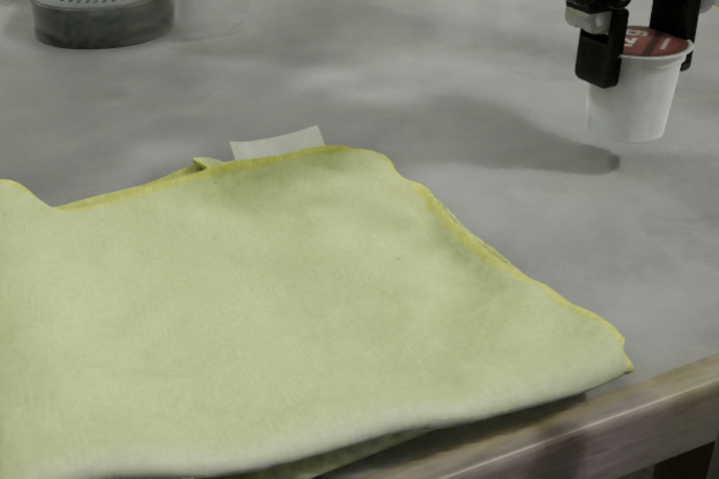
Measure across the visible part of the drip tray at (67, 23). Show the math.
Physical size: about 10.8 cm
Edge pixels: (33, 26), (179, 3)
Apparent size = sqrt((179 - 33)^2 + (26 - 3)^2) = 148 px
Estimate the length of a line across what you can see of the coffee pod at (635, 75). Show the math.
Physical size: about 5.7 cm
Edge pixels: (613, 141), (652, 29)
Apparent size = sqrt((652 - 613)^2 + (141 - 29)^2) = 119 px
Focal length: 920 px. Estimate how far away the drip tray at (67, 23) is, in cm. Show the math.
Depth = focal length * physical size / apparent size = 920 * 10.8 / 148 = 67.1 cm
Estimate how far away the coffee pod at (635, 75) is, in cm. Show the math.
Depth = focal length * physical size / apparent size = 920 * 5.7 / 119 = 44.1 cm
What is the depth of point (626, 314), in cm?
35.2
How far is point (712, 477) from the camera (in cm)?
28.7
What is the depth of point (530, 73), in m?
0.577
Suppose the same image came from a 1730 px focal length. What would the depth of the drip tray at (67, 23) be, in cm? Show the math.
Depth = focal length * physical size / apparent size = 1730 * 10.8 / 148 = 126.2 cm
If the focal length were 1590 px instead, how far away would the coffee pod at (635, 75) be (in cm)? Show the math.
Depth = focal length * physical size / apparent size = 1590 * 5.7 / 119 = 76.2 cm
